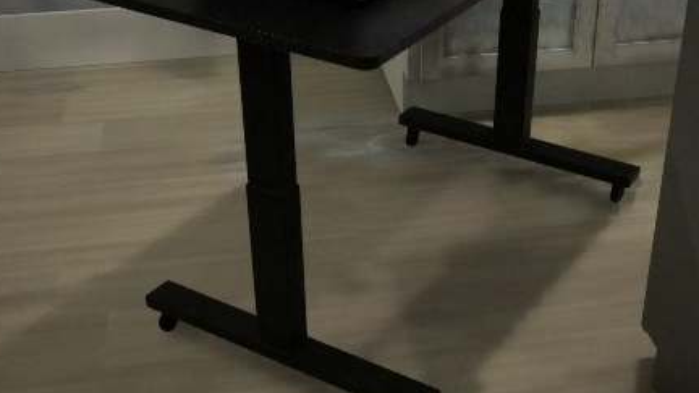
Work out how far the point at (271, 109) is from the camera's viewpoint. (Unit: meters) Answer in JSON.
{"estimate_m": 1.71}

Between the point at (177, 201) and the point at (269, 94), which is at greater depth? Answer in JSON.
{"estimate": "point at (177, 201)"}

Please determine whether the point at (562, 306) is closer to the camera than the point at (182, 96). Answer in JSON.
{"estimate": true}

